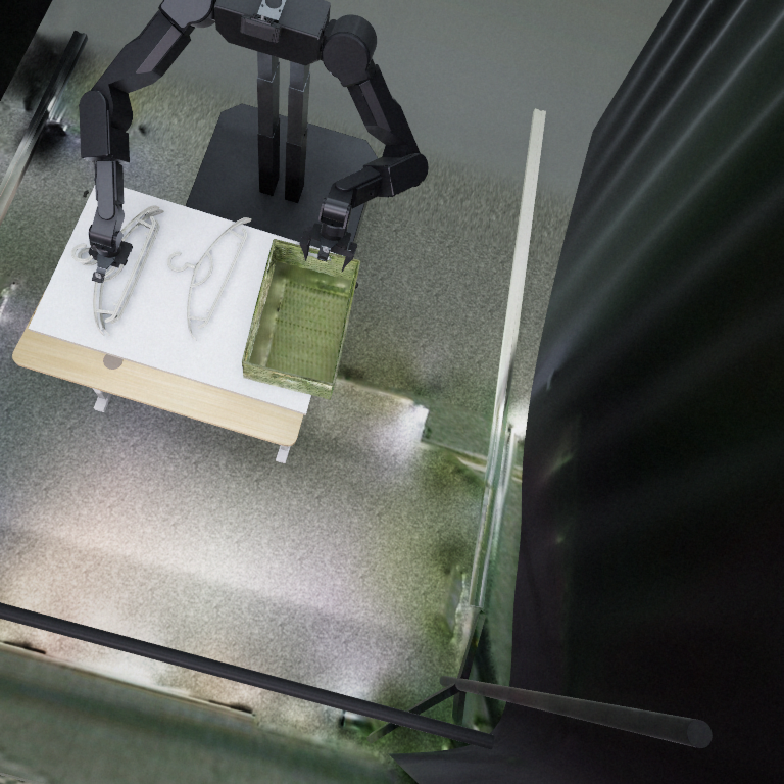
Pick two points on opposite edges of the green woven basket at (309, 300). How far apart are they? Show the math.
Actual size: about 26.2 cm
Edges: (255, 307), (347, 330)
Size in the image = sqrt((347 - 255)^2 + (330 - 307)^2) = 95 px
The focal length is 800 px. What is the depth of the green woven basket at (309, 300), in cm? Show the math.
Distance from the camera = focal length * actual size / size in the image = 800 * 26.2 / 95 = 220.6 cm
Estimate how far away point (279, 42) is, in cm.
198.6
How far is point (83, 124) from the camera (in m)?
2.039
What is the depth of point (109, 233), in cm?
208.7
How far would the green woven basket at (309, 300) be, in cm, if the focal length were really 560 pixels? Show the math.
Distance from the camera = focal length * actual size / size in the image = 560 * 26.2 / 95 = 154.4 cm
